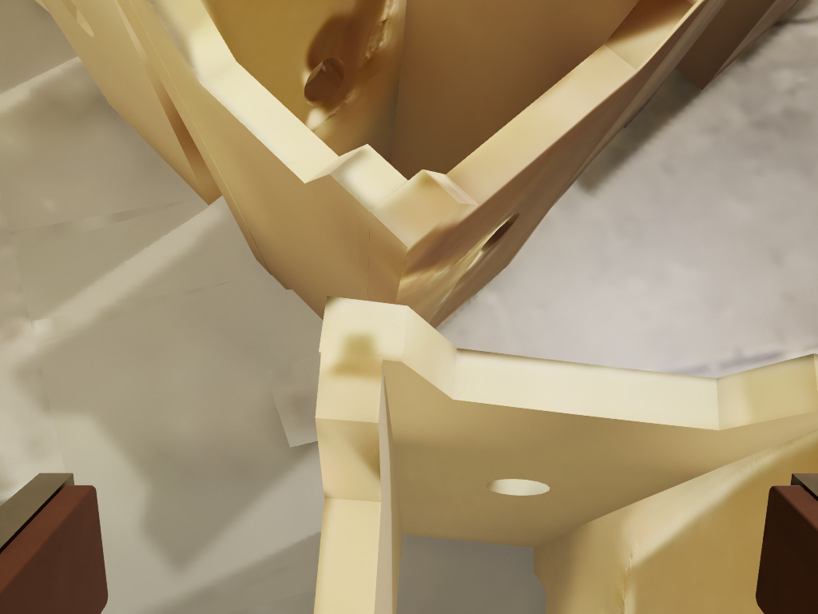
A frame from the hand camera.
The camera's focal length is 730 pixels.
Prompt: Should the end effector go left or right so it's aligned with the spot at pixel 269,225?
Response: From the hand's current position, the spot at pixel 269,225 is to the left.

Prompt: Is the spot at pixel 629,519 sitting left or right of the fingertips?
Response: To line up with the spot at pixel 629,519, the gripper must shift right.

Prompt: To get my fingers lined up with the spot at pixel 393,161, which way and how far do I move sideways?
Response: Laterally, the spot at pixel 393,161 lies away from the gripper tips by 9 mm left.

Prompt: remaining end effector advance to the spot at pixel 393,161?
Response: In the gripper's forward direction, the gap from the tips to the spot at pixel 393,161 measures 224 mm.

Prompt: How far from the camera would you say the spot at pixel 269,225 is?
Response: The spot at pixel 269,225 sits 219 mm from the camera.

Prompt: how far forward must the claw go to be level with the spot at pixel 629,519
Response: The gripper's remaining advance to be level with the spot at pixel 629,519 is 94 mm.

